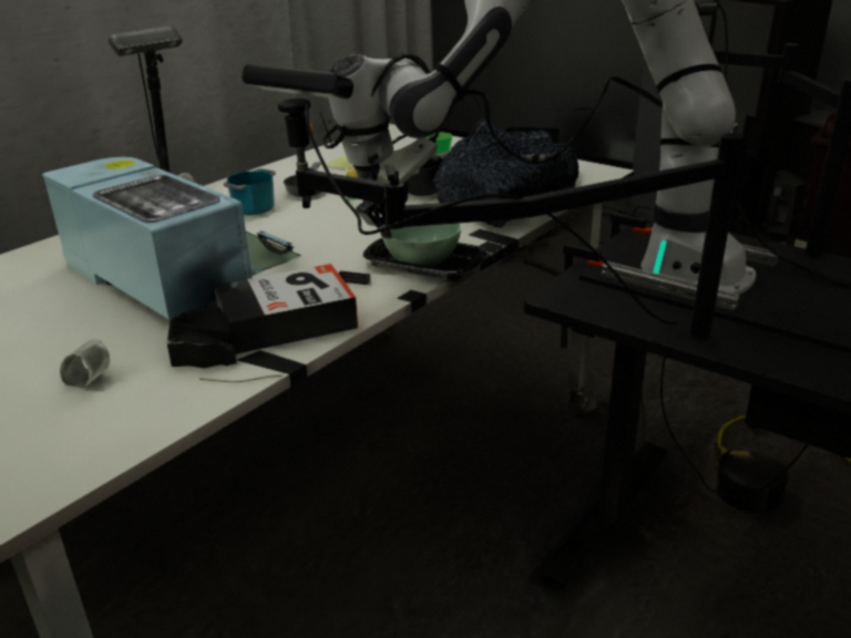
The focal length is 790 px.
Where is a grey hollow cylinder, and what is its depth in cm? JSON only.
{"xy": [100, 357], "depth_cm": 129.0}
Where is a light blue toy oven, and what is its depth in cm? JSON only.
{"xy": [208, 240], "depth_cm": 144.5}
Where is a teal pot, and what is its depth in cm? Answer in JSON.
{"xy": [258, 179], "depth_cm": 202.3}
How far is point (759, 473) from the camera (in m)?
2.09
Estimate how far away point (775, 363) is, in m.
1.34
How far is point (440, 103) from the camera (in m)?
1.32
